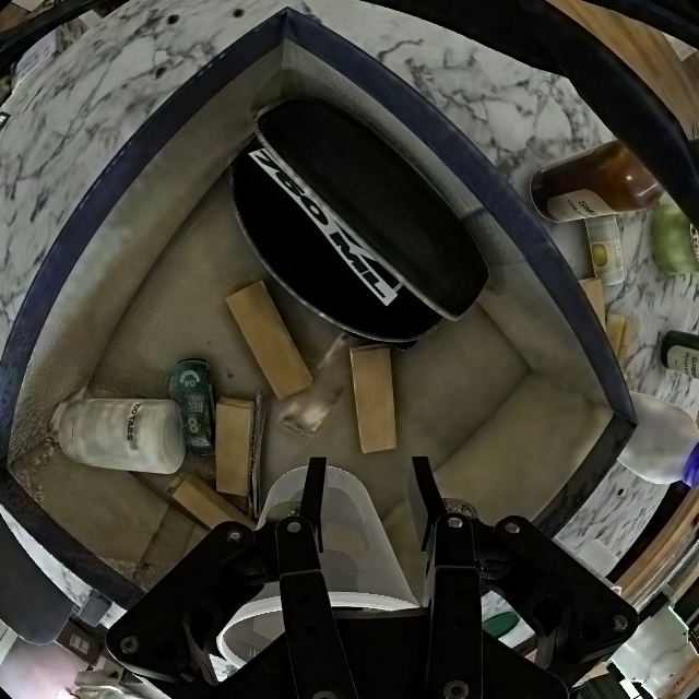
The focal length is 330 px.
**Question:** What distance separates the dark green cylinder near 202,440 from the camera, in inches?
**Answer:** 8.6 in

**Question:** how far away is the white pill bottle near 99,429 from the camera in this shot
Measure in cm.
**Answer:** 17.7 cm

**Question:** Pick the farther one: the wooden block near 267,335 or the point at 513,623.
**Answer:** the point at 513,623

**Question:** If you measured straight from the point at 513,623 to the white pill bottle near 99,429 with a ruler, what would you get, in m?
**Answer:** 0.592 m

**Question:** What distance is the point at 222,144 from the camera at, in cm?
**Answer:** 15.8 cm

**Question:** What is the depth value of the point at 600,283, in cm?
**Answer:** 22.9 cm

